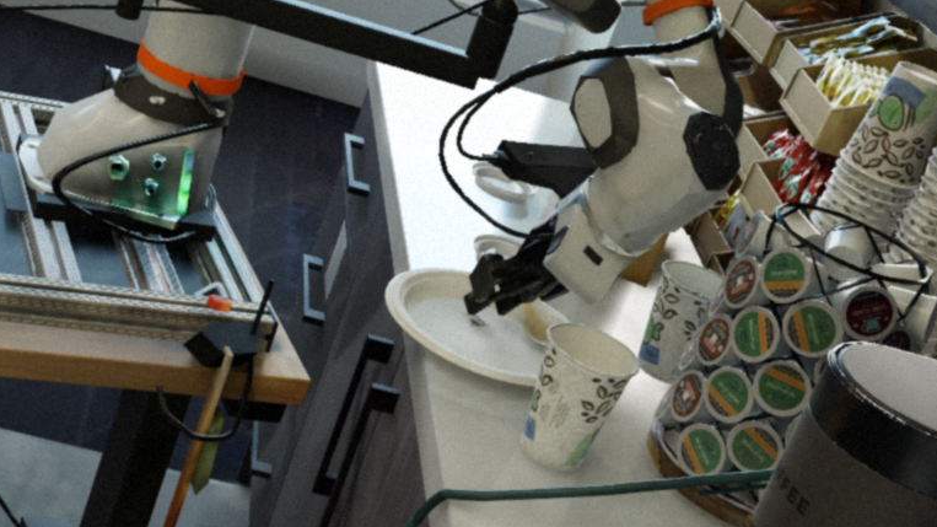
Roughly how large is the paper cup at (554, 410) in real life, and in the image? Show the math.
True span ≈ 13.3 cm
Edge pixels: (528, 454), (604, 332)
Span in the image = √((604 − 528)² + (454 − 332)²) = 144 px
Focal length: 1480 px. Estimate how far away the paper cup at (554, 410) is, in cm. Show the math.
Depth = focal length × true span / span in the image = 1480 × 13.3 / 144 = 136.7 cm
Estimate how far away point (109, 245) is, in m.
1.629
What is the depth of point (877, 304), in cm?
127.7
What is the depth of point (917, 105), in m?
1.517
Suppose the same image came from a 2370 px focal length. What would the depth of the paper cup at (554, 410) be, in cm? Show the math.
Depth = focal length × true span / span in the image = 2370 × 13.3 / 144 = 218.9 cm
